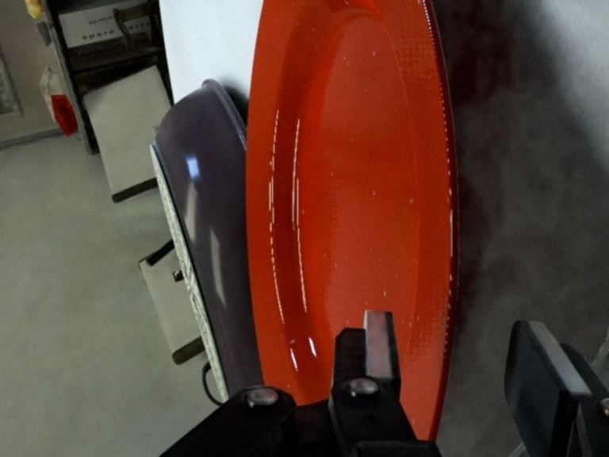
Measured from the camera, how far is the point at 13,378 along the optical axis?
1902 millimetres

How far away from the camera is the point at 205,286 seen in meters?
0.44

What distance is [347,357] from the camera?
148mm

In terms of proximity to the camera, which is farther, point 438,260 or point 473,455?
point 473,455

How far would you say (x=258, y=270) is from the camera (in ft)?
1.28

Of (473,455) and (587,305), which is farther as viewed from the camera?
(473,455)

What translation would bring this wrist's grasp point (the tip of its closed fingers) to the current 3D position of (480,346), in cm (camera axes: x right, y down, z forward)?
(2.5, 1.0, 6.3)

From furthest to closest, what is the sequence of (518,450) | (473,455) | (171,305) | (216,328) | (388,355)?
(171,305) > (216,328) > (473,455) > (518,450) > (388,355)

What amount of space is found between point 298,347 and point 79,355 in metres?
1.77

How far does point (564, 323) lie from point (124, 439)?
170.1 cm

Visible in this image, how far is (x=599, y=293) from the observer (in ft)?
0.61

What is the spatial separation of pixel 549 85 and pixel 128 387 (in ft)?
6.02

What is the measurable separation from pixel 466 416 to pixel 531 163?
94 mm

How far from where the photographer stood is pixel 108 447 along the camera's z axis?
1.72 m

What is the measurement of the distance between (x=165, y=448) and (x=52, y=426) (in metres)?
0.32

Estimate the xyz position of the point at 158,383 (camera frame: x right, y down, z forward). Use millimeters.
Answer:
(-405, 429, 1865)

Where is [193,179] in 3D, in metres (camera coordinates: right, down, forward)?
(-0.073, -0.032, 0.444)

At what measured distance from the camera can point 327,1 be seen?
286 mm

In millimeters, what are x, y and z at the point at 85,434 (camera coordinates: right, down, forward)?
(-568, 534, 1748)

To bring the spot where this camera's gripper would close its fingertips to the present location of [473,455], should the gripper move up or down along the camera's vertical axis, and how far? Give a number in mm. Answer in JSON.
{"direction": "down", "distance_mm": 48}

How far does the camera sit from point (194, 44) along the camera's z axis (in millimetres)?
598

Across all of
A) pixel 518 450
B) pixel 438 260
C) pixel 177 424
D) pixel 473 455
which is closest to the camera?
pixel 438 260

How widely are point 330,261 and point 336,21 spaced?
0.357ft

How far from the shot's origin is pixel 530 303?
8.37 inches

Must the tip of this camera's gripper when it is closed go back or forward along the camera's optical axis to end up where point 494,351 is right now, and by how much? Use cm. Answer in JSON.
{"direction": "forward", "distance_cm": 5.8}

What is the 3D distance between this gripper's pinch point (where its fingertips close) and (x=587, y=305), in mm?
49

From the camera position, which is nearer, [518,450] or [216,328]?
[518,450]
